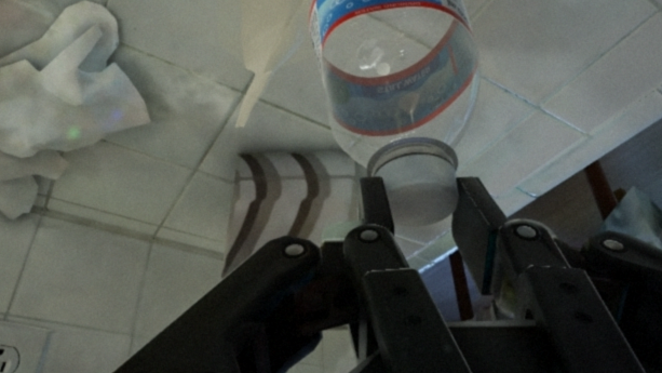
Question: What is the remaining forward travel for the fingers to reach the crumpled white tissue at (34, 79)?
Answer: 23.1 centimeters more.

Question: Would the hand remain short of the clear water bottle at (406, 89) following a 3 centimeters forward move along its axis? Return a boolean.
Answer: false

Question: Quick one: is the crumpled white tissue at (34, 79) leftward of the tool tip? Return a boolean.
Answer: true

